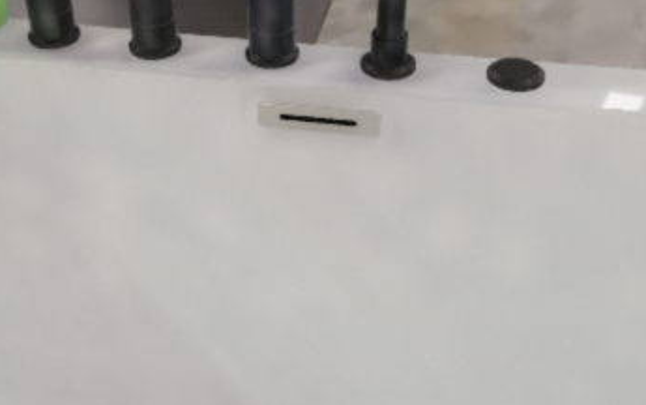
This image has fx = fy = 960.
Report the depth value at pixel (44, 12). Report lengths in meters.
~0.801 m
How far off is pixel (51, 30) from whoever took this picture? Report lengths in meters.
~0.812 m
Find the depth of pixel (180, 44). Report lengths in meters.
~0.817 m
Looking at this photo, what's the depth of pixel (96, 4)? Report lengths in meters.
~1.196 m
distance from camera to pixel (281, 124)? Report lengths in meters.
~0.790 m
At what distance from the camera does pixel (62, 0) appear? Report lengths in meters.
~0.803 m
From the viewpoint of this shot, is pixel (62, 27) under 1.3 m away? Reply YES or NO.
YES
